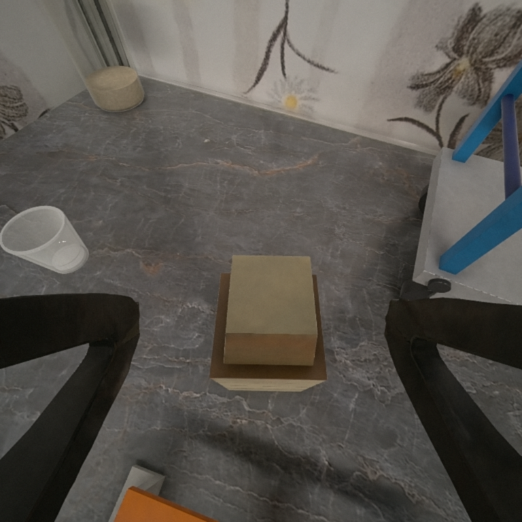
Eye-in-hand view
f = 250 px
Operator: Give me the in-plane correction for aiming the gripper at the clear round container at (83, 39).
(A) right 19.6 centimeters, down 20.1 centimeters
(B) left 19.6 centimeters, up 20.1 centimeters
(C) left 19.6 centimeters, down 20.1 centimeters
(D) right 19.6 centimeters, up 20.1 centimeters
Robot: B
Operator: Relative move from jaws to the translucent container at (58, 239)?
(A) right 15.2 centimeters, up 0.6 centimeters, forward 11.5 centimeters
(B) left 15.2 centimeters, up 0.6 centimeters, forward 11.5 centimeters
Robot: B
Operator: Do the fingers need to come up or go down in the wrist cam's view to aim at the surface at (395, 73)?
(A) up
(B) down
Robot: A
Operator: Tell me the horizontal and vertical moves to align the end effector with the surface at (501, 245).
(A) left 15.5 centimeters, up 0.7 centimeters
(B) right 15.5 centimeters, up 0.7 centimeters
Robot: B
